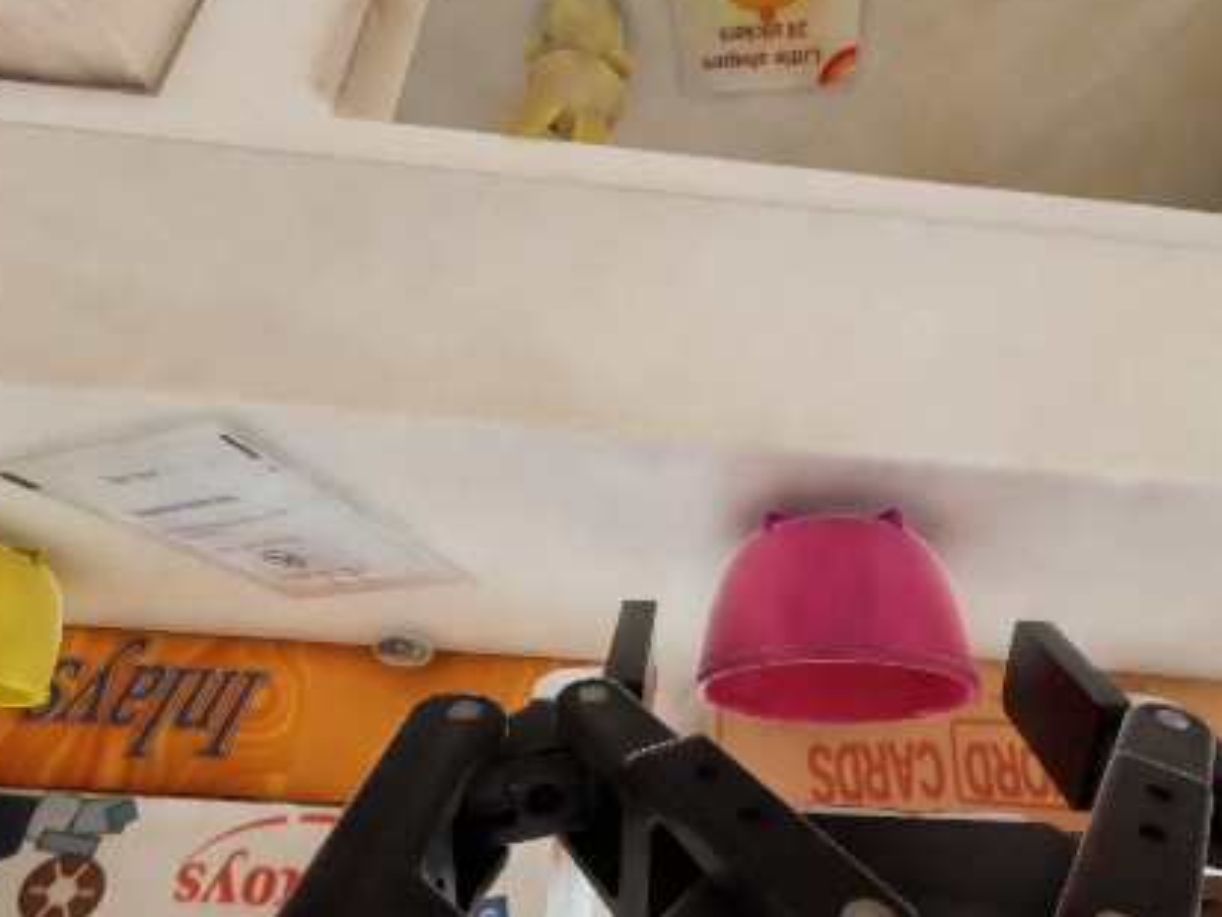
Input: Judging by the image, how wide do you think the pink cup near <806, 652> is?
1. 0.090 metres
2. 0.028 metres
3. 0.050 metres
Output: 3.
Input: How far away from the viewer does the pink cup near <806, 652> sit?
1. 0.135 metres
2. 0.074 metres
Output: 1.
